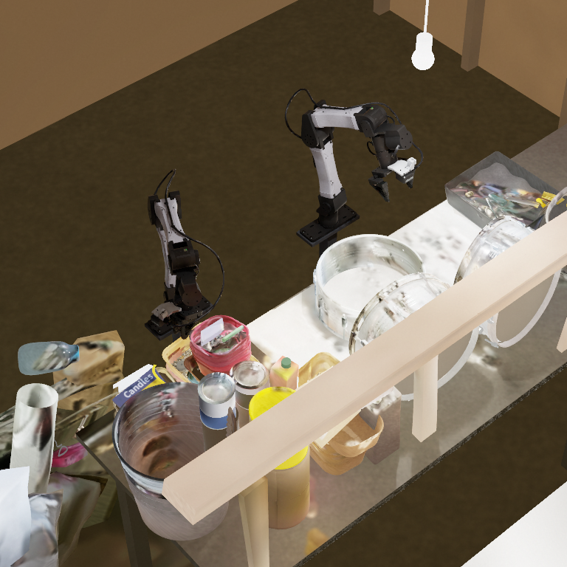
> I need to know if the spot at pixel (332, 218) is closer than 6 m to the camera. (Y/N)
Y
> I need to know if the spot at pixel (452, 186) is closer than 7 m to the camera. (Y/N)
Y
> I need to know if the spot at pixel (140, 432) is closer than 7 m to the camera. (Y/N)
Y
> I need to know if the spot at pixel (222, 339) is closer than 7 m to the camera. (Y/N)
Y
